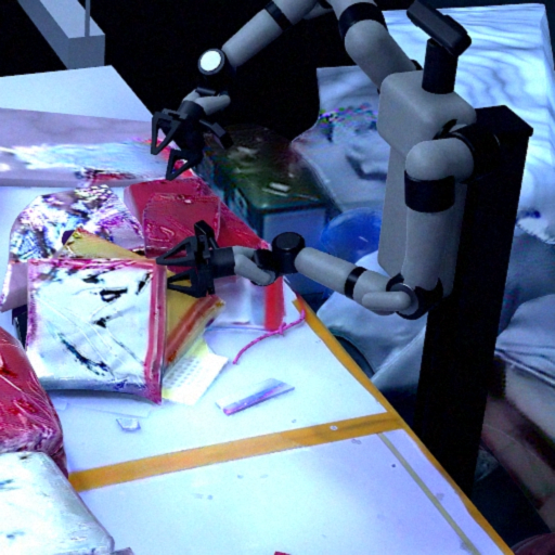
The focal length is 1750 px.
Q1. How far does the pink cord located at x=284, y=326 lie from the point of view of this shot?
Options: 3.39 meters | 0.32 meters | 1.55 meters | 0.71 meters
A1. 3.39 meters

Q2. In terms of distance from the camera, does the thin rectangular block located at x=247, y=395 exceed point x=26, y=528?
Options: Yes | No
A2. Yes

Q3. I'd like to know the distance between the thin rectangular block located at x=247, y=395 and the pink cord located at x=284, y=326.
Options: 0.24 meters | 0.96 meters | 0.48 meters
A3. 0.24 meters

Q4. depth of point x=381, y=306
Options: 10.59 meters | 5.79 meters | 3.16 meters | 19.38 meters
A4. 3.16 meters

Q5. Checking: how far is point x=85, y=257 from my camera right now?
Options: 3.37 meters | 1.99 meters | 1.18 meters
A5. 3.37 meters

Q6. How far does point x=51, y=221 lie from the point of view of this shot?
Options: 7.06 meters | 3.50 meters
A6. 3.50 meters

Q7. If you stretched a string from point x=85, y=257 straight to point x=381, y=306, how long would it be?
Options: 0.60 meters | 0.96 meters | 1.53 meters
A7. 0.60 meters

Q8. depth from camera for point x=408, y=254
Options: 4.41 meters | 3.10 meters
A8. 3.10 meters

